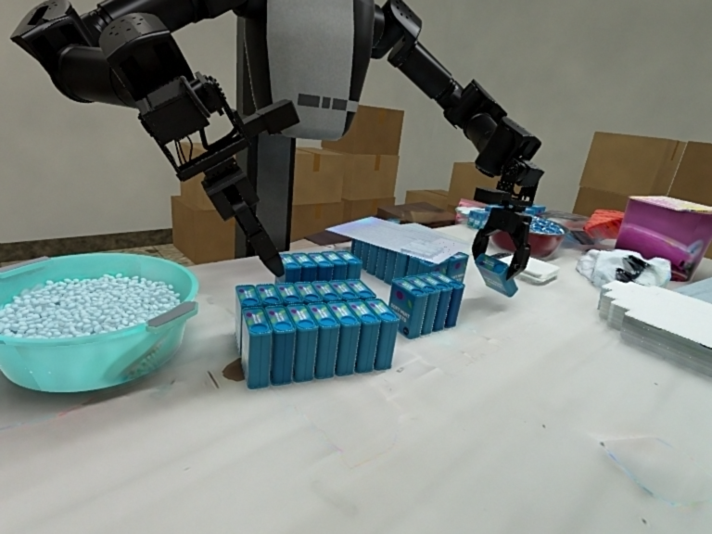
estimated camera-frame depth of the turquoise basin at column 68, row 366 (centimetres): 55.1
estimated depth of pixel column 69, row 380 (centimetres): 56.6
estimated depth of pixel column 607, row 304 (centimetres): 102.5
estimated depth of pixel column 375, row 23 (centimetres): 100.0
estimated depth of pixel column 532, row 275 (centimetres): 123.5
